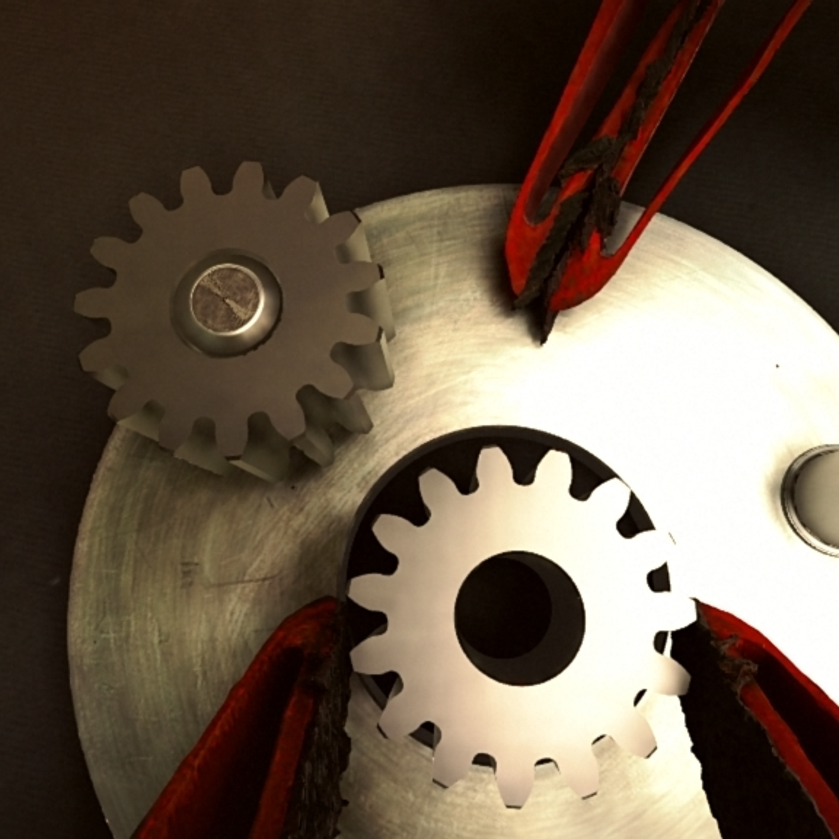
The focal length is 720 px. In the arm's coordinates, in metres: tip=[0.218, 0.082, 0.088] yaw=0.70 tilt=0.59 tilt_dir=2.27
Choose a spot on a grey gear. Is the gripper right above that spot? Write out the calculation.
Grey gear: at (306, 254)
Spot straight below the gripper: (496, 631)
Gap right in the picture ≈ -0.026 m
Gap up in the picture ≈ 0.052 m
Picture right, in the arm's axes = (cos(yaw), sin(yaw)) = (cos(0.70), sin(0.70)) = (0.765, 0.644)
Picture up, in the arm's axes = (-sin(yaw), cos(yaw)) = (-0.644, 0.765)
Move = gap right × picture right + gap up × picture up = -0.026 × (0.765, 0.644) + 0.052 × (-0.644, 0.765) = (-0.053, 0.023) m
Goal = tip + move = (0.218, 0.082) + (-0.053, 0.023) = (0.165, 0.105) m
Length of the move = √((-0.053)² + 0.023²) = 0.058 m
Lined up (within 0.02 m)? 0.058 ≥ 0.02, so no
